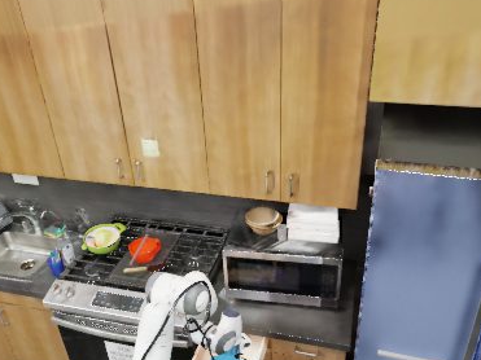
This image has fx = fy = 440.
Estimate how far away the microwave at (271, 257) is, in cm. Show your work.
Physical size ≈ 53.6 cm
Edge pixels: (223, 254), (342, 262)
Size in the image = sqrt((342 - 223)^2 + (262 - 254)^2) = 119 px
Distance from the camera = focal length * physical size / size in the image = 440 * 53.6 / 119 = 198.2 cm
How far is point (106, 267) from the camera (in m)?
2.352
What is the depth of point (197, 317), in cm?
155.4
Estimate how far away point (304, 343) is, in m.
1.981
